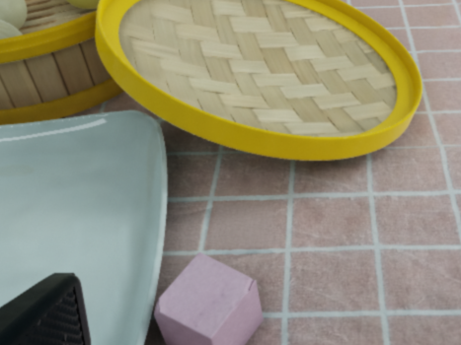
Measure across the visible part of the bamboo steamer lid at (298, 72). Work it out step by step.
Physical size ~ 21.7 cm
Edge pixels: (95, 22), (419, 103)
Size in pixels = sqrt((419 - 95)**2 + (103 - 22)**2) = 334 px
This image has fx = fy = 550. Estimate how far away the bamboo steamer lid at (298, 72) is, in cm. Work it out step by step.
Distance from the camera = focal length * physical size / size in pixels = 550 * 21.7 / 334 = 35.7 cm
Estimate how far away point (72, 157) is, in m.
0.354
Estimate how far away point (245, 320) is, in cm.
25.1
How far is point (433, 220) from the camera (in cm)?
31.3
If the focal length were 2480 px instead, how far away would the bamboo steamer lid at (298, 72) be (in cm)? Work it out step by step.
Distance from the camera = focal length * physical size / size in pixels = 2480 * 21.7 / 334 = 161.1 cm
